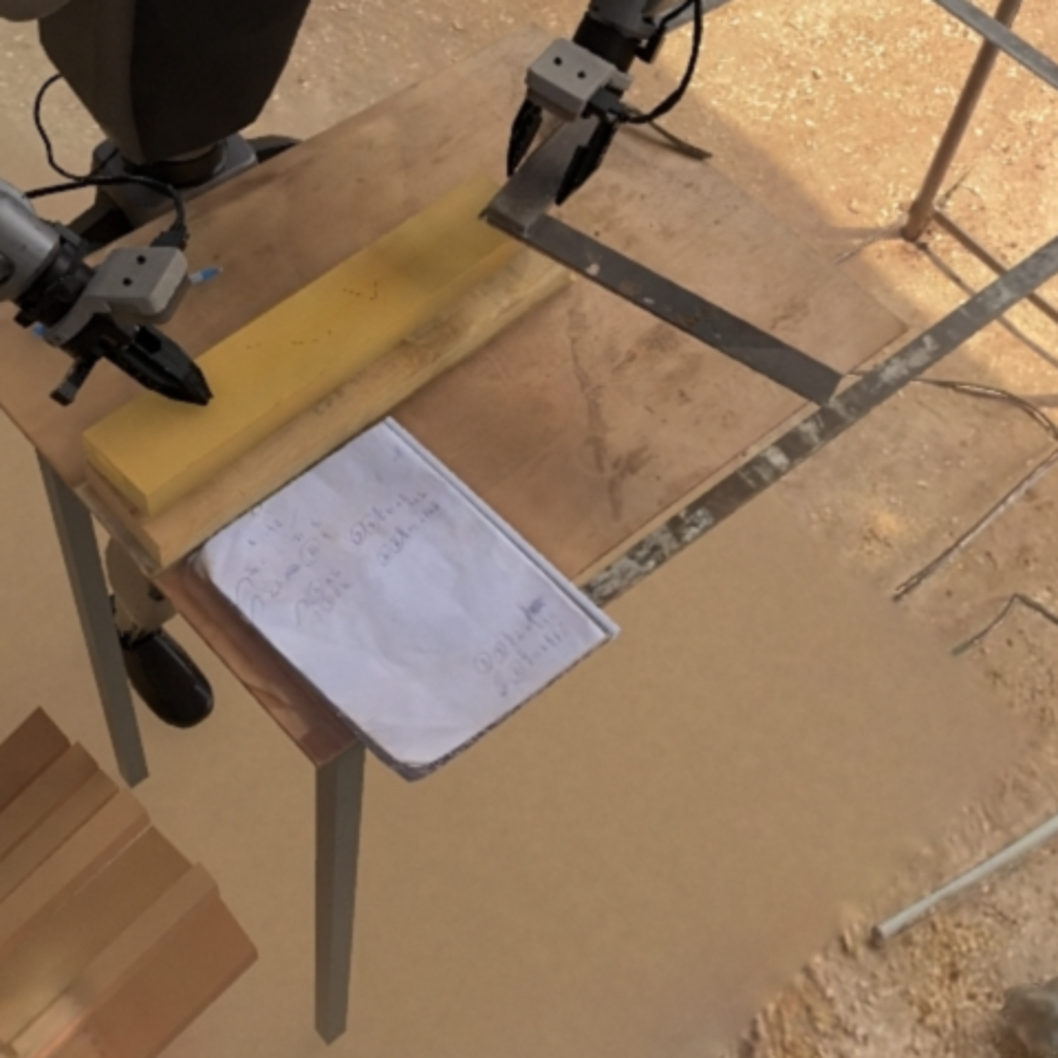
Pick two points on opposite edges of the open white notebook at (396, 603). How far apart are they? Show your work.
True size ≈ 18.4 cm
Edges: (310, 687), (493, 511)
Size in the image = √((493 - 310)² + (687 - 511)²) = 254 px
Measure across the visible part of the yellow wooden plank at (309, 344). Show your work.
True size ≈ 7.5 cm
Edges: (281, 302), (336, 385)
Size in the image = √((336 - 281)² + (385 - 302)²) = 100 px
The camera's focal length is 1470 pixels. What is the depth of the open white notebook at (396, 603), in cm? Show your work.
Depth = focal length × true size / size in the image = 1470 × 18.4 / 254 = 106.5 cm
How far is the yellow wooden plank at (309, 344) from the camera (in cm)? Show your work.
Depth = focal length × true size / size in the image = 1470 × 7.5 / 100 = 110.2 cm
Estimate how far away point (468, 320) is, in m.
1.151
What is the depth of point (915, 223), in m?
2.423
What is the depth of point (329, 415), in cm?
107.6
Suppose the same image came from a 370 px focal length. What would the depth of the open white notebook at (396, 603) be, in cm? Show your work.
Depth = focal length × true size / size in the image = 370 × 18.4 / 254 = 26.8 cm
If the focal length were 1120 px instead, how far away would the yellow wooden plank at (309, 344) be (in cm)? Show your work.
Depth = focal length × true size / size in the image = 1120 × 7.5 / 100 = 84.0 cm
